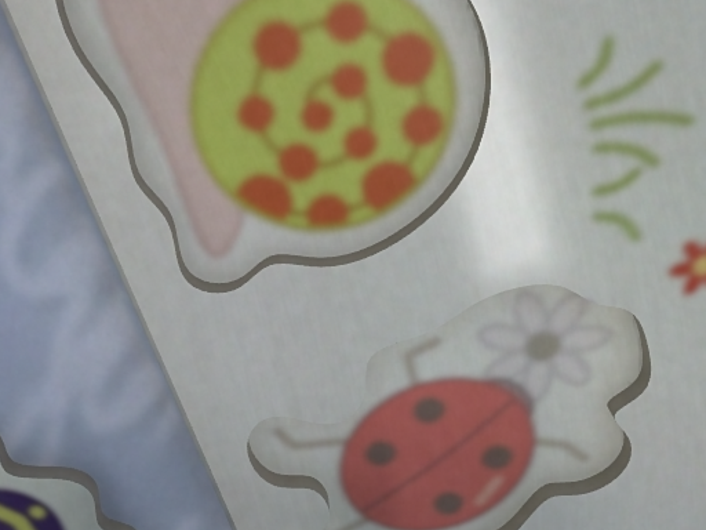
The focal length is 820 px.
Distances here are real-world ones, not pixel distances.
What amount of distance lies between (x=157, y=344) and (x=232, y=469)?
0.03m

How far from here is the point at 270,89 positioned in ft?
0.36

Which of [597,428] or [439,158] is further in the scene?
[597,428]

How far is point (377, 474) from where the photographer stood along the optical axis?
139 millimetres

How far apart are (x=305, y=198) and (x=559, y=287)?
4.1cm

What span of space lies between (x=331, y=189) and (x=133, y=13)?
0.04 metres

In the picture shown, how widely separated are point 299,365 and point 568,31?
59 millimetres

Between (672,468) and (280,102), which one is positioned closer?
(280,102)

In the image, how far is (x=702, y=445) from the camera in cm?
13.6

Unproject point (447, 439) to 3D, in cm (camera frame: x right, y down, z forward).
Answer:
(1.6, 2.9, 13.6)

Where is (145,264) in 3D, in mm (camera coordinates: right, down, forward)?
(-30, 0, 116)

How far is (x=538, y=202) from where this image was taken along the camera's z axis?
4.58 inches

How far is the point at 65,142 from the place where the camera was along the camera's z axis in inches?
4.26

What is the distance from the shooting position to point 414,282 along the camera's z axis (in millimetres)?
120

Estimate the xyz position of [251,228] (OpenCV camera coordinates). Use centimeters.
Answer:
(-1.5, -0.5, 11.9)

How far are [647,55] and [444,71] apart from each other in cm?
2.5

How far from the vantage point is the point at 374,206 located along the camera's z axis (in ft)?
0.39

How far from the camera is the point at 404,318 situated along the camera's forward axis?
0.12m

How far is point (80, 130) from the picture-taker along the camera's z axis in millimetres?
108
